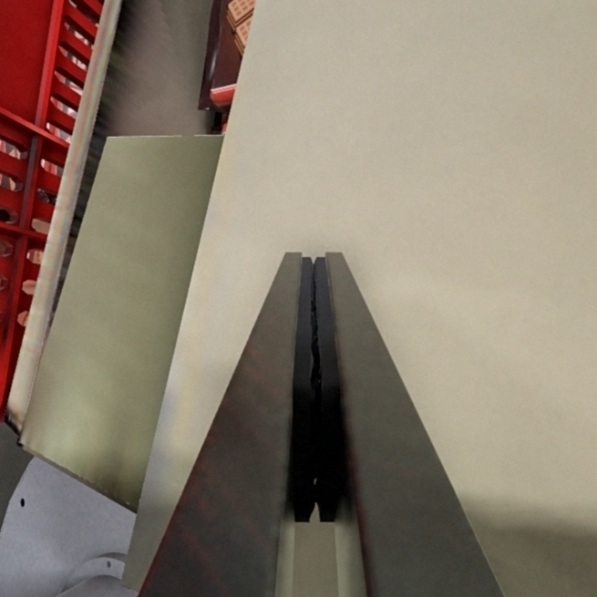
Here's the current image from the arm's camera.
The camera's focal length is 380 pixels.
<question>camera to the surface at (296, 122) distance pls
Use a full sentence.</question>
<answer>Looking through the camera, the surface at (296, 122) is about 11.2cm away.</answer>
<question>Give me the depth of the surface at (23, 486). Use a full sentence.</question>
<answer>The surface at (23, 486) appears at a camera distance of 50.9cm.</answer>
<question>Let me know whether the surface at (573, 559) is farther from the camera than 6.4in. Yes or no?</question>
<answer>No</answer>
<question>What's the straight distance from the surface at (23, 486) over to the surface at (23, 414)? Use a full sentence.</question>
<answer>Taking depth into account, the surface at (23, 486) and the surface at (23, 414) are 46.4cm apart.</answer>
